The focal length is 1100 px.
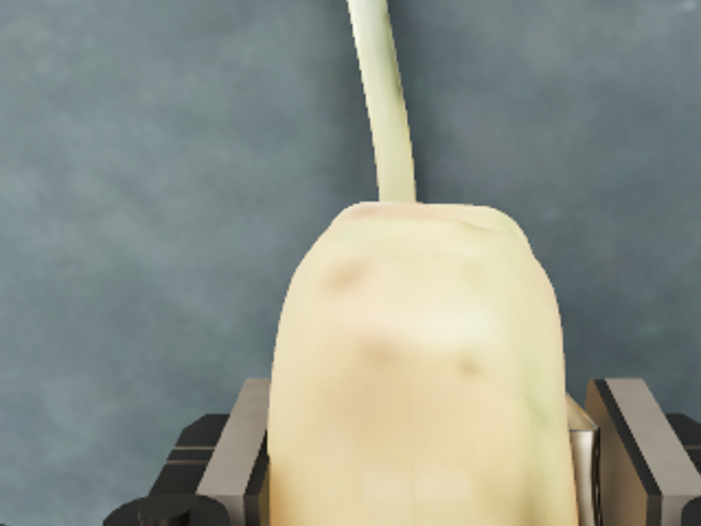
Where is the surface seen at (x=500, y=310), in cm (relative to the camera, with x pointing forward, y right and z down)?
(12.4, 1.7, 0.5)

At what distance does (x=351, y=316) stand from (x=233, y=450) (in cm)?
2.0

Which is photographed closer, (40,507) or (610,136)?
(610,136)

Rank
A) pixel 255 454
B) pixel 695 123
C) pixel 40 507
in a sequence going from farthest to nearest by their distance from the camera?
1. pixel 40 507
2. pixel 695 123
3. pixel 255 454

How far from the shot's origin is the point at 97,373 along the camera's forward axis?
205 millimetres

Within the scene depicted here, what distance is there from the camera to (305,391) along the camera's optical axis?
4.68 inches

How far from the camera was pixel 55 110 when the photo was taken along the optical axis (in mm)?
191

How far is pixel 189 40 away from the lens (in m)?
0.186

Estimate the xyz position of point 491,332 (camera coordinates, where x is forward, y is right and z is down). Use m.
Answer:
(0.121, 0.016, 0.008)

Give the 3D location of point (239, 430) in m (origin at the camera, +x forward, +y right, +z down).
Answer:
(0.130, -0.013, 0.020)

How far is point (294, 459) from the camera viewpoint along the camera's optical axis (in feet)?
0.385

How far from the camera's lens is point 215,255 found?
0.644ft

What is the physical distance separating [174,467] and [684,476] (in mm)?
58

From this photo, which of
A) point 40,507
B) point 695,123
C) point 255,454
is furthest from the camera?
point 40,507

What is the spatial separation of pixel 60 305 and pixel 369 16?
0.253 feet

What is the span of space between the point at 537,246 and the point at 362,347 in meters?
0.079

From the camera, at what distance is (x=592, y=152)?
0.610ft

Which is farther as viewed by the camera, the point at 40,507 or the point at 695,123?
the point at 40,507

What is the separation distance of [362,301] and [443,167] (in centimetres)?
6.9

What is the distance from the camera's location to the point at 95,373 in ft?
0.672

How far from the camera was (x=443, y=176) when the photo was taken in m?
0.189
